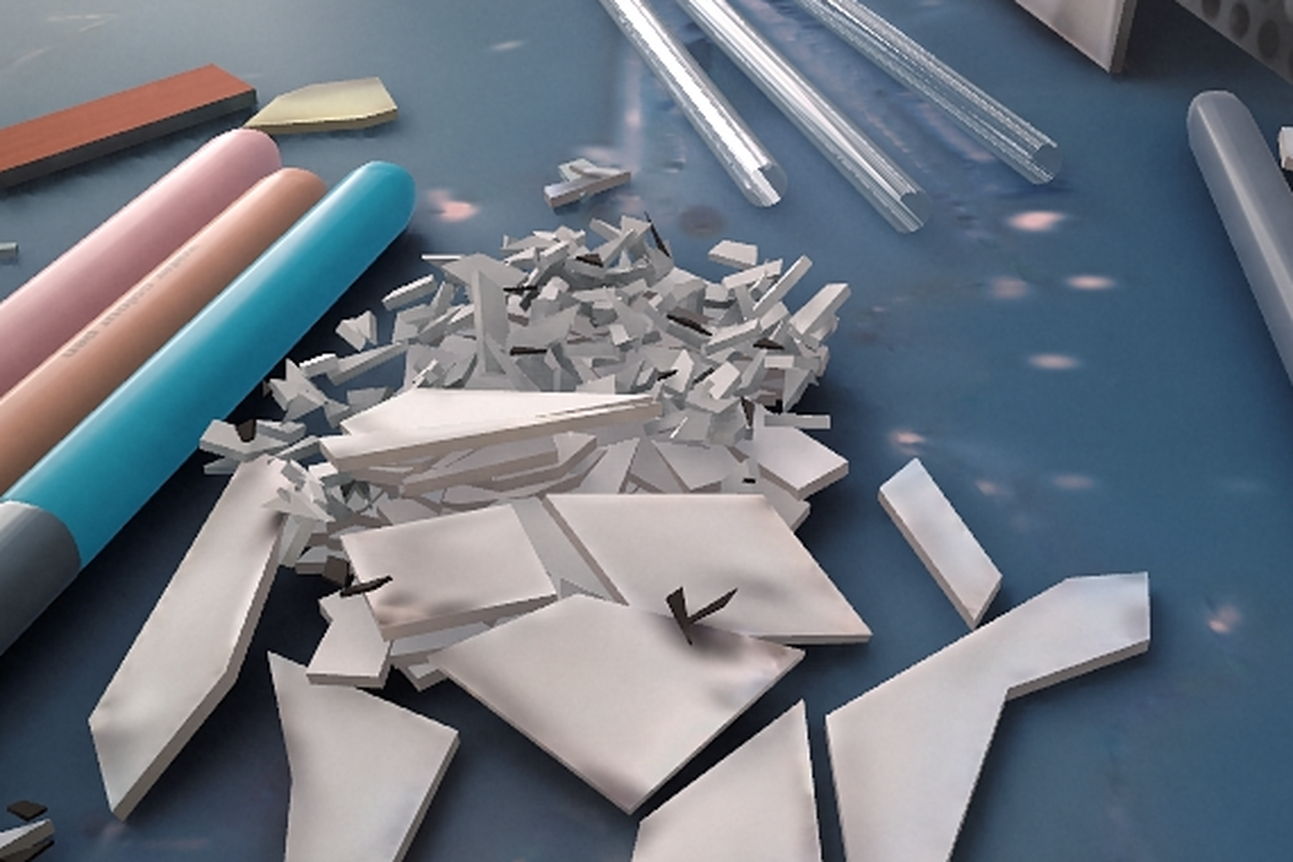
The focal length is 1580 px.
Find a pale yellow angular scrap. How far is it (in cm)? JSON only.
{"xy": [311, 107], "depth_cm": 28.4}
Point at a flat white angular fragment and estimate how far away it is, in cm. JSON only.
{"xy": [672, 693], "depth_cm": 16.9}
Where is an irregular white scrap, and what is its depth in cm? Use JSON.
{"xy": [876, 763], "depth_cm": 16.8}
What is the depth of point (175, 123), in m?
0.278
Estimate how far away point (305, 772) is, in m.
0.164
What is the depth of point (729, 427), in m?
0.200
